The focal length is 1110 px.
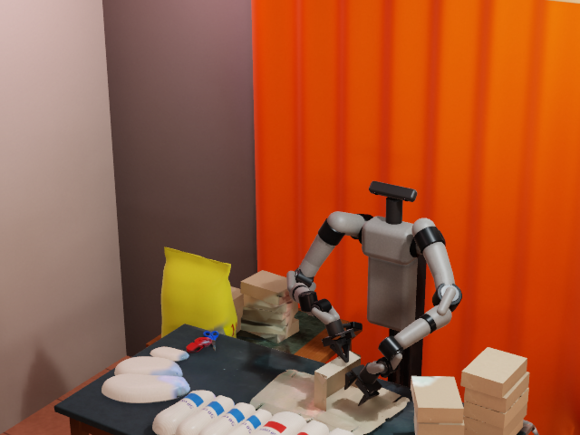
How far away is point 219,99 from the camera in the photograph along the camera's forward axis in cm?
495.1

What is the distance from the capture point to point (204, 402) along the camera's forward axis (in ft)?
12.166

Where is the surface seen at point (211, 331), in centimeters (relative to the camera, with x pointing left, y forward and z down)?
(30.5, 433.0, 44.3)

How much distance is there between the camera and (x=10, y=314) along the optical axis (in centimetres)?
504.8

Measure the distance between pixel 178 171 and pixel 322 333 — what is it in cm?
114.0

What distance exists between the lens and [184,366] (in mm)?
4027

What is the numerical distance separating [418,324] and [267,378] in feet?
2.088

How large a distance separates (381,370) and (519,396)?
0.444 m

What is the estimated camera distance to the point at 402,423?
12.033 ft

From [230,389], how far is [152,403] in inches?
10.91

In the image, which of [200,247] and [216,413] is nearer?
[216,413]

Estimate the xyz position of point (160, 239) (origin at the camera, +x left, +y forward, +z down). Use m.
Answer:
(0.630, 5.431, 0.108)

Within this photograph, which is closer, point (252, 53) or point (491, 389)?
point (491, 389)

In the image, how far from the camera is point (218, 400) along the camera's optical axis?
145.01 inches

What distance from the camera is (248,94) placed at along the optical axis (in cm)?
485.4

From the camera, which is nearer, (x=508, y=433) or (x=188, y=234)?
(x=508, y=433)

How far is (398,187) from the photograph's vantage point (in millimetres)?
3915
